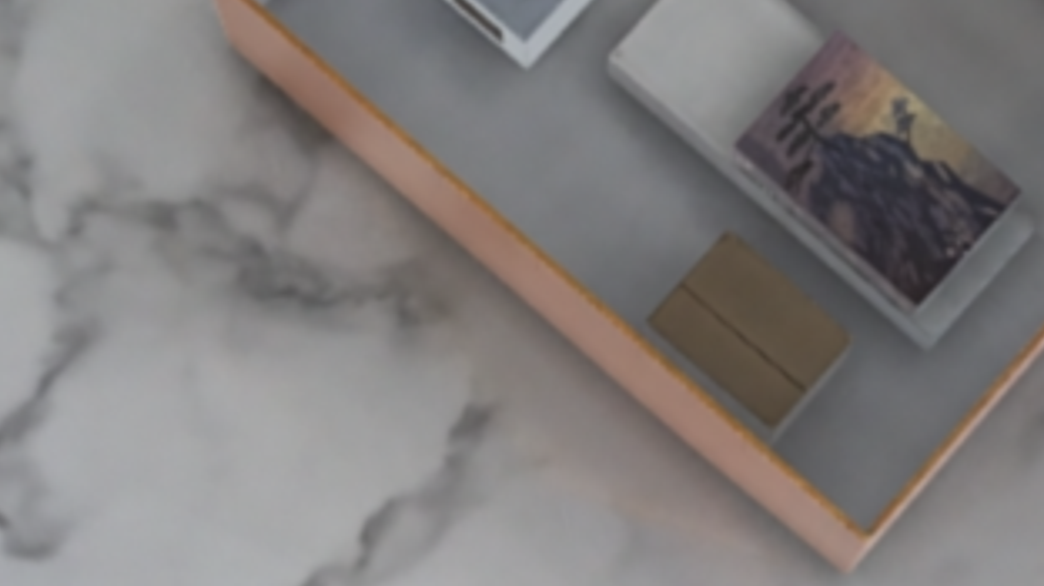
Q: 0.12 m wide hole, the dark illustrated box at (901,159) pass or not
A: Yes.
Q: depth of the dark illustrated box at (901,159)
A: 1.38 m.
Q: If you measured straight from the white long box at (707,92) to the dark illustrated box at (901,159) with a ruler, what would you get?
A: 0.07 m.
